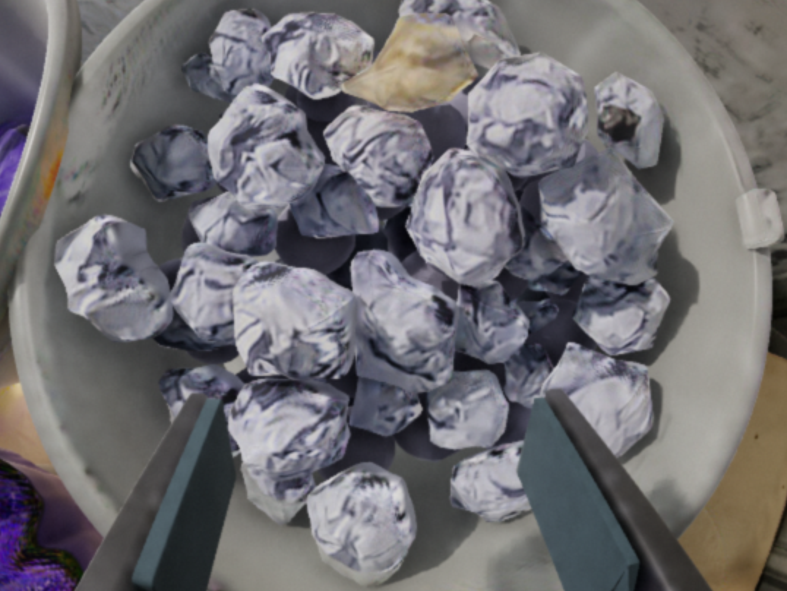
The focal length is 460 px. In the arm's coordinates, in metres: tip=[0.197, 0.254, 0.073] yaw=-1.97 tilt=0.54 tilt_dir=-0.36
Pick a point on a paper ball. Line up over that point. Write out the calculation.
Paper ball: at (277, 338)
Where the gripper would land: (369, 404)
Gap right in the image ≈ -0.028 m
Gap up in the image ≈ 0.024 m
Image right, in the arm's axes = (cos(yaw), sin(yaw)) = (cos(-1.97), sin(-1.97)) = (-0.389, -0.921)
Image up, in the arm's axes = (-sin(yaw), cos(yaw)) = (0.921, -0.389)
Move = gap right * image right + gap up * image up = -0.028 * (-0.389, -0.921) + 0.024 * (0.921, -0.389) = (0.033, 0.016) m
Target = tip + move = (0.197, 0.254) + (0.033, 0.016) = (0.230, 0.270) m
Length of the move = sqrt(0.033^2 + 0.016^2) = 0.037 m
Already lined up (within 0.02 m)? 0.037 >= 0.02, so no
